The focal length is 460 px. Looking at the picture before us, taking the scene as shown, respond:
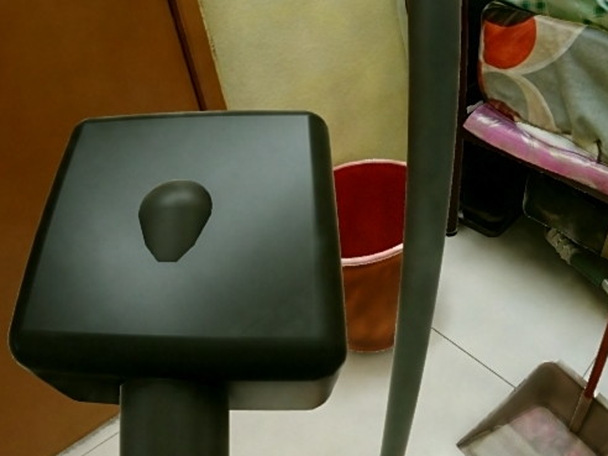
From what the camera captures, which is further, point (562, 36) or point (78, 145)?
point (562, 36)

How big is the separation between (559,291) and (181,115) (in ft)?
3.698

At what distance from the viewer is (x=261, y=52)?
2.455ft

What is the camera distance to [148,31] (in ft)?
2.021

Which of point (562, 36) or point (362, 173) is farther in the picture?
point (362, 173)

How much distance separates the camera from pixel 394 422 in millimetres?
257

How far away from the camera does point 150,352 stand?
46 mm

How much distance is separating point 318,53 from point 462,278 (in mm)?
620

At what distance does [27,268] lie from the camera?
0.167 feet

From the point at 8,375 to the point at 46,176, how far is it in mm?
377

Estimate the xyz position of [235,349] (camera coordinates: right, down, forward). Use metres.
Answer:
(-0.007, 0.013, 0.047)

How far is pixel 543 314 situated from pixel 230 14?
0.889 metres

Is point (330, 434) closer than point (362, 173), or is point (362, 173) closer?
point (330, 434)

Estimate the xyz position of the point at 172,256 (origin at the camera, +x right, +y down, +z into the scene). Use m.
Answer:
(-0.015, 0.003, 0.052)

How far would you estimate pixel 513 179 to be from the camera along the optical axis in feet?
3.568

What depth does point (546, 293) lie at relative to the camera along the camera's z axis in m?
0.988

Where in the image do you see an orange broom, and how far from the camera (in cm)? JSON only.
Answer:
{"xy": [443, 26], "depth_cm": 13.2}

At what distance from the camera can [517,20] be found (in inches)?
29.58
